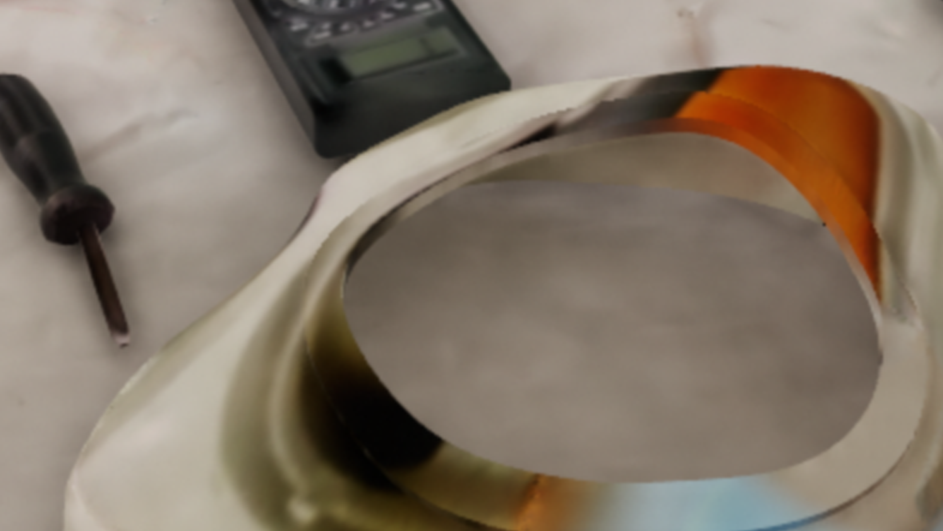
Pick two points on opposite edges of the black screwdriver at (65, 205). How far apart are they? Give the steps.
True size: about 2.2 cm
Endpoints: (38, 223), (95, 187)
Apparent size = sqrt((95 - 38)^2 + (223 - 187)^2) = 67 px
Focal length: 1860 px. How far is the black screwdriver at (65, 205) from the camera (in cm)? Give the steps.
Distance = focal length * true size / apparent size = 1860 * 2.2 / 67 = 61.1 cm
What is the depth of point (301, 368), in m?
0.525
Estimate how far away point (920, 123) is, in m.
0.534
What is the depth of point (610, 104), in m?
0.570
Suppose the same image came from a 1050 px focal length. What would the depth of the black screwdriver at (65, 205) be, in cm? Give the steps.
Distance = focal length * true size / apparent size = 1050 * 2.2 / 67 = 34.5 cm
